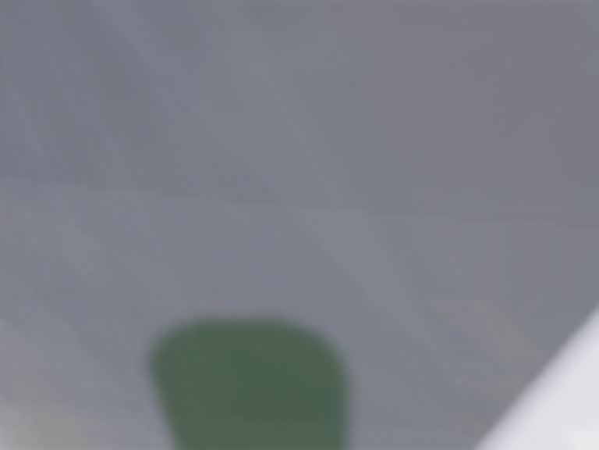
the surface at (108, 365) camera range: 0.034 m
viewer distance to the surface at (387, 40): 0.021 m
measured depth of the surface at (79, 6): 0.021 m
